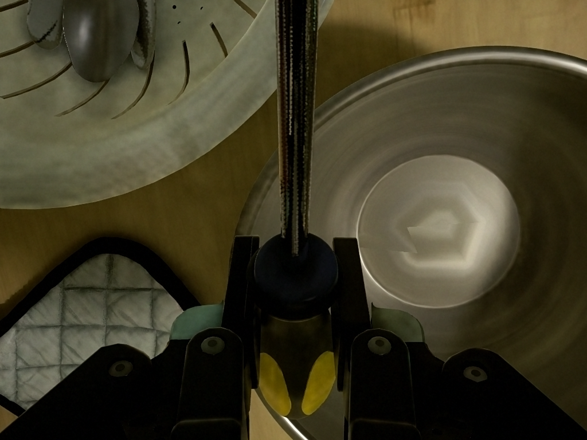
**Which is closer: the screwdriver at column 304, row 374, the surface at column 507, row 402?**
The surface at column 507, row 402

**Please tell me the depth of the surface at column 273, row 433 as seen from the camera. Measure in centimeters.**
Approximately 40.2 cm

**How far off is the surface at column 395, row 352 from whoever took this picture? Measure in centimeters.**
Approximately 11.1 cm

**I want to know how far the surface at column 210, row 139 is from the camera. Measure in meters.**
Approximately 0.190 m

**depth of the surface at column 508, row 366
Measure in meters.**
Approximately 0.108 m

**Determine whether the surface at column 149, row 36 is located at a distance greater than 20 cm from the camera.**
Yes

